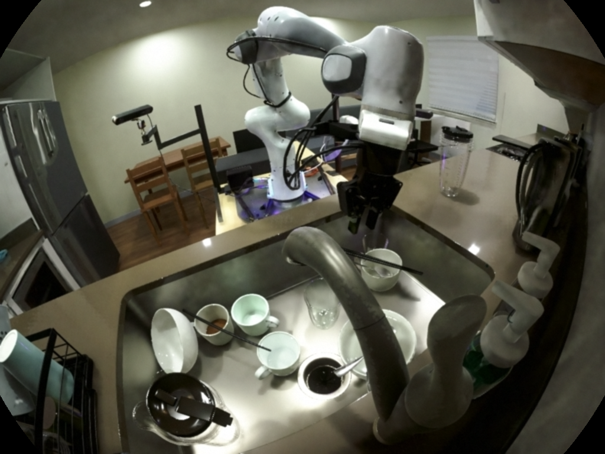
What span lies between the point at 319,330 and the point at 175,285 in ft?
1.189

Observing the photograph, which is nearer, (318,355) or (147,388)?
(147,388)

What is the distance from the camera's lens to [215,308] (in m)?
0.540

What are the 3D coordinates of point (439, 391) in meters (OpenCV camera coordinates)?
(0.072, 0.086, 0.090)

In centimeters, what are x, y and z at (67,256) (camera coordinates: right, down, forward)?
(-164.5, 20.5, 108.4)

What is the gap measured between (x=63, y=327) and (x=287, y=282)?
627 mm

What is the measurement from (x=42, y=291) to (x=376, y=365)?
1734 millimetres

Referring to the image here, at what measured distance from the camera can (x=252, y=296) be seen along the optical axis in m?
0.556

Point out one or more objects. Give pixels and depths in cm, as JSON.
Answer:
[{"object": "tap lever", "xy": [451, 334], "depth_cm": 6.5}, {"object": "dark glossy container", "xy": [540, 196], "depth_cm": 32.5}, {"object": "tap spout", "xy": [382, 379], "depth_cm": 16.0}]

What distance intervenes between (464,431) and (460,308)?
0.282 meters

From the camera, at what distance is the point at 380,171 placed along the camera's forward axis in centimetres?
34.3

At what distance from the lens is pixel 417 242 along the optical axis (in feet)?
1.903

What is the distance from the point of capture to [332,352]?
49.1 centimetres

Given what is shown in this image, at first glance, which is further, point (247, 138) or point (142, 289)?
point (247, 138)

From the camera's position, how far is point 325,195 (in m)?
1.078

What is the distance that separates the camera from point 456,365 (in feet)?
0.262

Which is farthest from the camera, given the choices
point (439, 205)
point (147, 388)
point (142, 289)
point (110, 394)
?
point (439, 205)

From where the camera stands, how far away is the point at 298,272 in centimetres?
65.5
